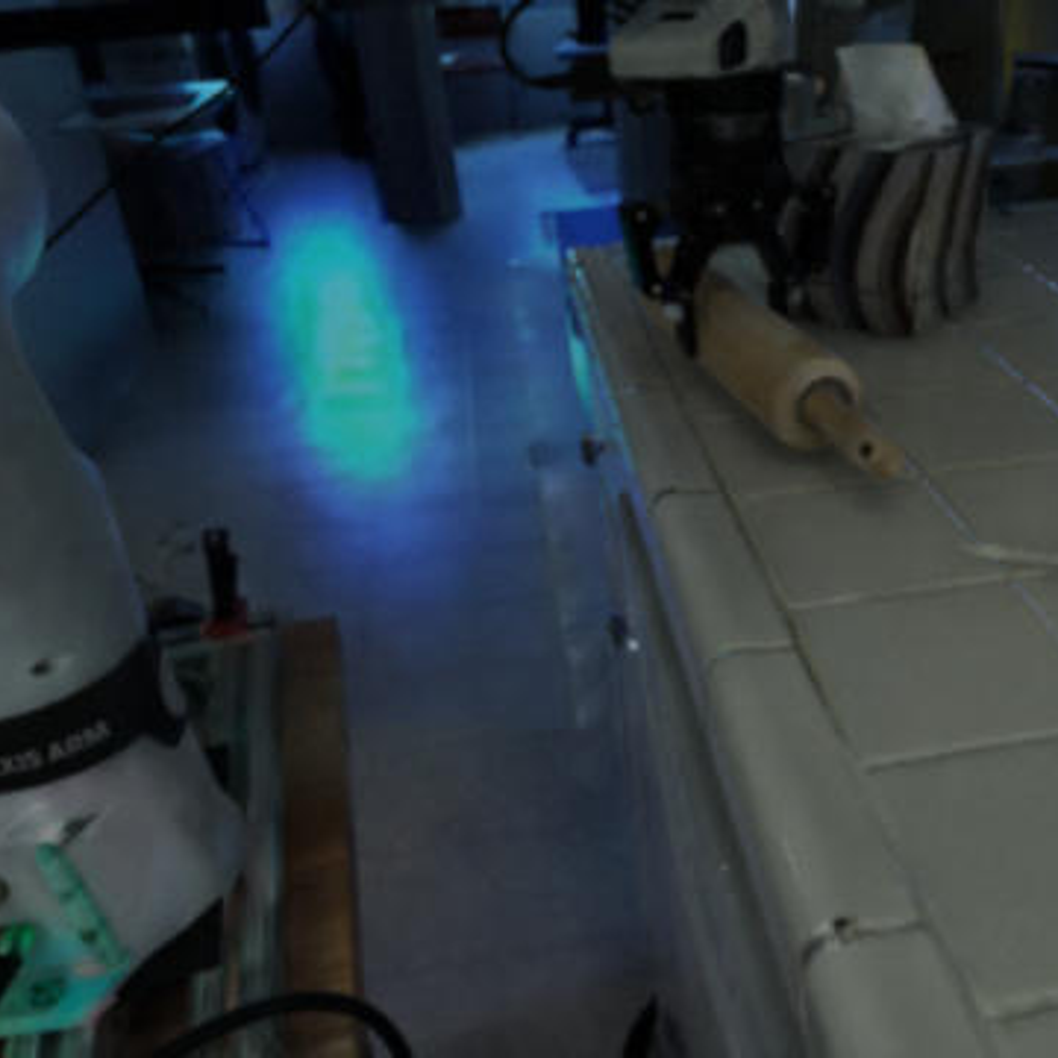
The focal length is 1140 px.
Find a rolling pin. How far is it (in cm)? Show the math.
Location: (797, 380)
Edge pixels: (763, 422), (820, 344)
Size in pixels = sqrt((820 - 763)^2 + (422 - 344)^2) = 97 px
Actual size: about 5.5 cm
Distance = focal length * actual size / size in pixels = 1140 * 5.5 / 97 = 64.6 cm
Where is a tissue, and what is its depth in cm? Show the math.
Location: (912, 98)
Edge pixels: (846, 100), (936, 80)
Size in pixels = sqrt((936 - 846)^2 + (100 - 80)^2) = 92 px
Actual size: about 6.6 cm
Distance = focal length * actual size / size in pixels = 1140 * 6.6 / 92 = 81.8 cm
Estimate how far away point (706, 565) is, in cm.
55.5
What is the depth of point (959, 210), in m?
0.82
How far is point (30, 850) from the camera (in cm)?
49.2
